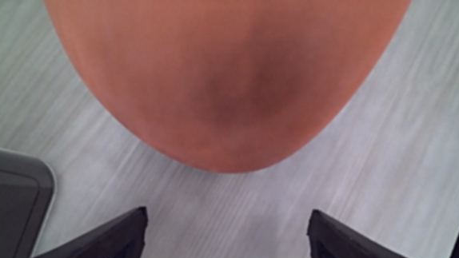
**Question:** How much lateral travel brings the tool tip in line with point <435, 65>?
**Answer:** right by 0.156 meters

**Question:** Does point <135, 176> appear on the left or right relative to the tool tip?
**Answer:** left

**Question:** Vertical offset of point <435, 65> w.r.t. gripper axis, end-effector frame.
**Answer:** up by 0.067 meters

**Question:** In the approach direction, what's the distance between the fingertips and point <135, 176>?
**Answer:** ~0.038 meters

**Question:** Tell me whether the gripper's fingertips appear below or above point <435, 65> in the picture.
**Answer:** below

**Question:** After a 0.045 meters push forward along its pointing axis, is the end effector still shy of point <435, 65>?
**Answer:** yes

